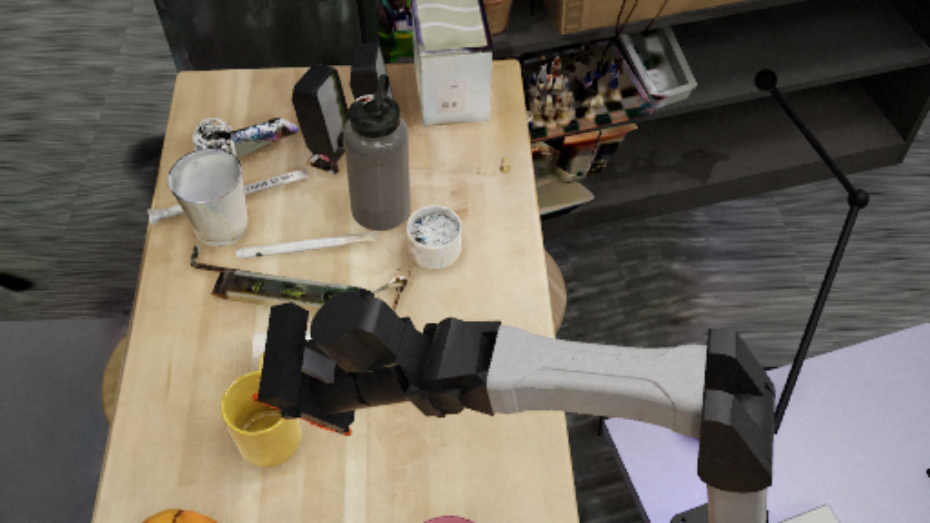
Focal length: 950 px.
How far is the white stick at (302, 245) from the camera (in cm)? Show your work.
Real size ≈ 20.9 cm
Opposite edges: (236, 254), (377, 236)
Size in pixels = √((377 - 236)² + (254 - 236)²) = 142 px
Distance = focal length · real size / size in pixels = 950 · 20.9 / 142 = 139.8 cm
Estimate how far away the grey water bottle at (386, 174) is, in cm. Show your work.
Real size ≈ 9.0 cm
Opposite edges: (347, 176), (410, 173)
Size in pixels = √((410 - 347)² + (176 - 173)²) = 63 px
Distance = focal length · real size / size in pixels = 950 · 9.0 / 63 = 135.7 cm
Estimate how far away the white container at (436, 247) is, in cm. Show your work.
Real size ≈ 9.4 cm
Opposite edges: (434, 205), (434, 268)
Size in pixels = 268 - 205 = 63 px
Distance = focal length · real size / size in pixels = 950 · 9.4 / 63 = 141.7 cm
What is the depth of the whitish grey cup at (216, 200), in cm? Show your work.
Real size ≈ 14.8 cm
Opposite edges: (192, 151), (237, 241)
Size in pixels = √((237 - 192)² + (241 - 151)²) = 101 px
Distance = focal length · real size / size in pixels = 950 · 14.8 / 101 = 139.2 cm
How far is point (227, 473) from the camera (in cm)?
120.7
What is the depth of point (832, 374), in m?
1.495
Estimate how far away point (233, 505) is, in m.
1.181
